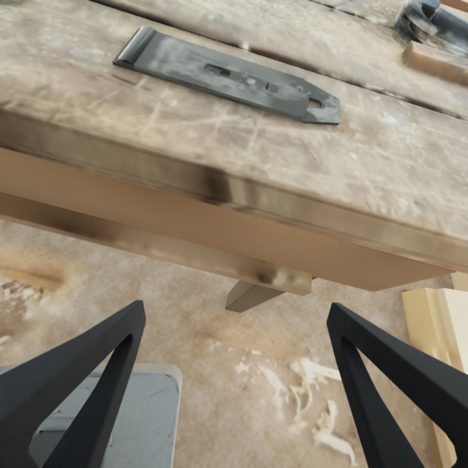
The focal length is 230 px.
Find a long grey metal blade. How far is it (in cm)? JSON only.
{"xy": [200, 69], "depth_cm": 17.9}
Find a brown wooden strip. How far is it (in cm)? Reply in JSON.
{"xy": [412, 52], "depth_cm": 23.9}
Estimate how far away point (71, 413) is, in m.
0.56
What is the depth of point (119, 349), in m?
0.10
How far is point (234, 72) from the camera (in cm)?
18.5
